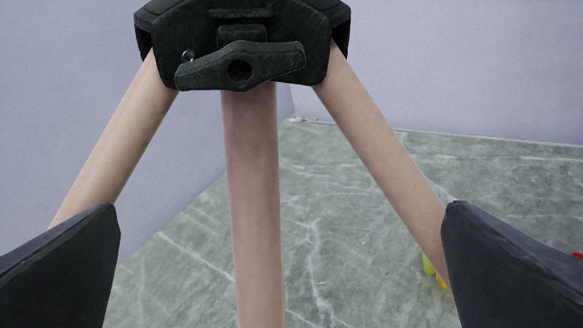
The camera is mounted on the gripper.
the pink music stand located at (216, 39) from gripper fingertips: 5.4 centimeters
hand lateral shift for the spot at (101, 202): left: 5.2 centimeters
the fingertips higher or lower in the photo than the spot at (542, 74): lower
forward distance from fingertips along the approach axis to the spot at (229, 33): 4.6 centimeters
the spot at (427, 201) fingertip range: 5.3 centimeters
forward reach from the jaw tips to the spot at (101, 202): 1.5 centimeters
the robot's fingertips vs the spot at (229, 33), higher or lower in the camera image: lower
